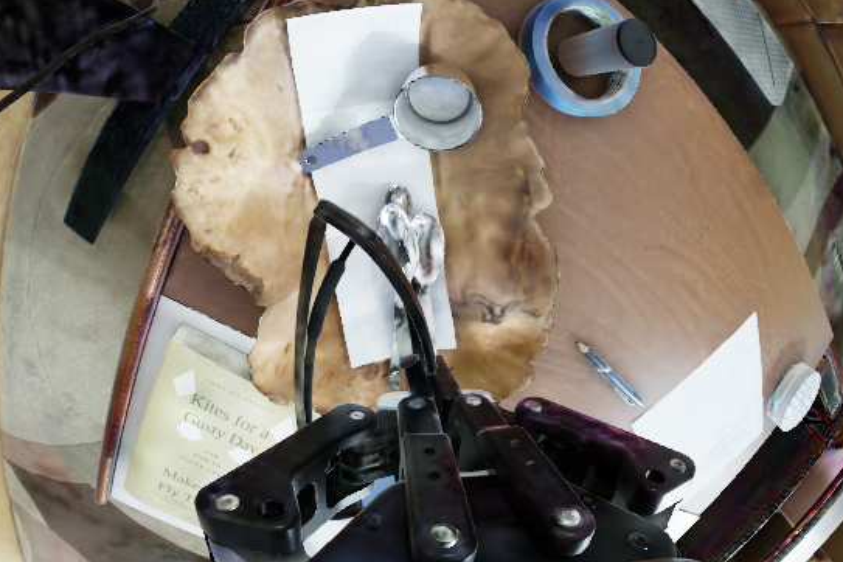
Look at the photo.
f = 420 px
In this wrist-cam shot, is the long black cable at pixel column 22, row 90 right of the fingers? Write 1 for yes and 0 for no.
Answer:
0
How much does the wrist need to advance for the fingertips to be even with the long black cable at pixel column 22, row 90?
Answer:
0.087 metres
